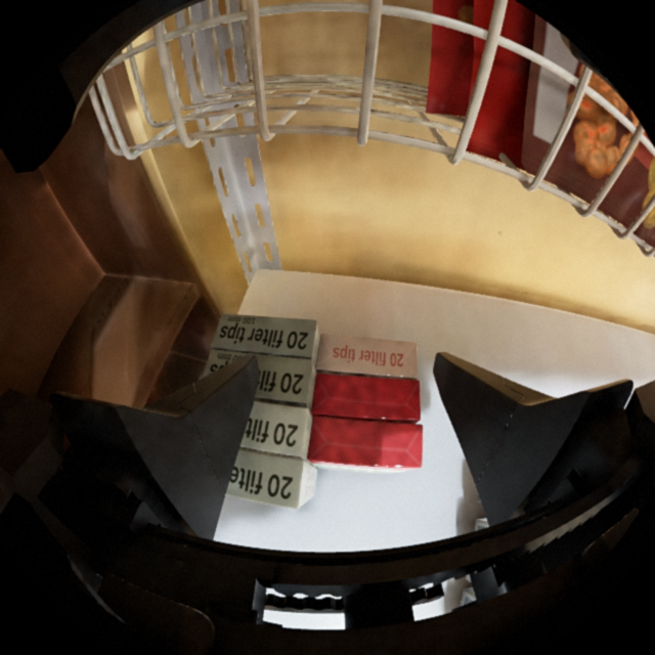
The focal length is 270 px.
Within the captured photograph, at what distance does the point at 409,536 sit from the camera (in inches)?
6.08

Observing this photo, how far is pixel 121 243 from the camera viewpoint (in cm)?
30.4

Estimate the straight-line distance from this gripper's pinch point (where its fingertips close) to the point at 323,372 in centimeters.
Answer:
3.4

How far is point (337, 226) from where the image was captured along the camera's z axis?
270 mm

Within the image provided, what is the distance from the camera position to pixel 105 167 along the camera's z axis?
0.638ft

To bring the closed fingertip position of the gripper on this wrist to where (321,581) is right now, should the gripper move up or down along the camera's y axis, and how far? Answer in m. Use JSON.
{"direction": "down", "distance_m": 0.016}

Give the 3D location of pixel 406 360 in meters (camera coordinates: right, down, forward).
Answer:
(0.043, 0.018, 0.141)

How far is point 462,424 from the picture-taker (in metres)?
0.085

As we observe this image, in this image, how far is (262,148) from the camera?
0.202 m

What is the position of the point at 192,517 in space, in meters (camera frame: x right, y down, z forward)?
(-0.036, 0.051, 0.053)

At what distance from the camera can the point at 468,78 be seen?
6.1 cm

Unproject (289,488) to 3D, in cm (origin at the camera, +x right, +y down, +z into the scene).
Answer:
(-1.6, 6.7, 9.6)

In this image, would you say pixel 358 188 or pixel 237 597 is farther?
pixel 358 188

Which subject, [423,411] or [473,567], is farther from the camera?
[423,411]

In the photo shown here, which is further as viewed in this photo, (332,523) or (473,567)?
(332,523)

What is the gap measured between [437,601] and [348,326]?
0.265 meters

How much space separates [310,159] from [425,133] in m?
0.103

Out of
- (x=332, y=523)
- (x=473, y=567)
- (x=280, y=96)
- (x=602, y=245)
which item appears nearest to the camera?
(x=473, y=567)

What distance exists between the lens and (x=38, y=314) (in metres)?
0.251

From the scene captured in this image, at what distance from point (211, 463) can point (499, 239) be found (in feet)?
1.018

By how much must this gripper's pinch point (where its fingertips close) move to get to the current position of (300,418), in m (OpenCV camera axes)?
(-0.021, 0.024, 0.002)

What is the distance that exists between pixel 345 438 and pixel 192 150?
0.281 m

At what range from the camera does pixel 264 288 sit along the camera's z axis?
11.31 inches

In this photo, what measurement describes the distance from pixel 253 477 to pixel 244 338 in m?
0.070

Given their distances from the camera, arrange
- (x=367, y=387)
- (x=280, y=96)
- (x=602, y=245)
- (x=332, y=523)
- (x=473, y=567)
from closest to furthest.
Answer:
(x=473, y=567)
(x=280, y=96)
(x=367, y=387)
(x=332, y=523)
(x=602, y=245)

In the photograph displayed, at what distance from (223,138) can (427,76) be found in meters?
0.170

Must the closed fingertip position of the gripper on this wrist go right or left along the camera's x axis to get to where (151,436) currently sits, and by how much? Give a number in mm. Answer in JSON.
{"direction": "left", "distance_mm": 45}
